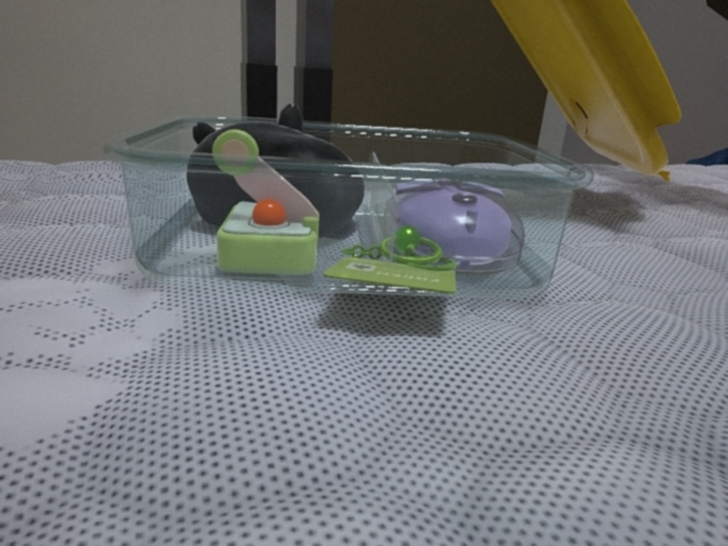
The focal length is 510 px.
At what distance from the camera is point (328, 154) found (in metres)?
0.247

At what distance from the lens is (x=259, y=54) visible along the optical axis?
818mm

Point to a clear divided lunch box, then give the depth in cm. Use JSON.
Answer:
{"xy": [163, 209], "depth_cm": 18.2}

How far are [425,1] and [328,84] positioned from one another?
927 millimetres

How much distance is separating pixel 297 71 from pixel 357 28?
774mm

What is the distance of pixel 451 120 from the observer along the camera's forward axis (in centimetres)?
176.8

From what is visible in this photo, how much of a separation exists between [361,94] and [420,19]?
29.3 centimetres

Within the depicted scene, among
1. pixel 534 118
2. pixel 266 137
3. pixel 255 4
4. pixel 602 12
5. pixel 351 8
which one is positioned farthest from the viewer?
pixel 534 118

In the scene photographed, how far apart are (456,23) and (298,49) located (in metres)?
0.960

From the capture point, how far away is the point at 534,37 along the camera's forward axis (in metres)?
0.377

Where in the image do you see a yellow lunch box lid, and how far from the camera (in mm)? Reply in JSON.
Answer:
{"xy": [590, 81], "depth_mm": 332}

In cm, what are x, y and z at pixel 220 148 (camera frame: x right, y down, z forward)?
(-5.6, -4.8, 19.9)

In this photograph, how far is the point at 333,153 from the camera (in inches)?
9.86

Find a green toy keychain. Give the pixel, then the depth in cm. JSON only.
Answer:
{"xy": [418, 277], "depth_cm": 18.2}

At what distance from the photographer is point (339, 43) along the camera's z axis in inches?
61.13

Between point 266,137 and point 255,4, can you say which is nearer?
point 266,137

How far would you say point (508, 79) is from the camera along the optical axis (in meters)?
1.780

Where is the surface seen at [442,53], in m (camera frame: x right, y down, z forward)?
(0.255, -0.717, 1.669)

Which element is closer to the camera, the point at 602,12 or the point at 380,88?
the point at 602,12

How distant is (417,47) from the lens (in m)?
1.635
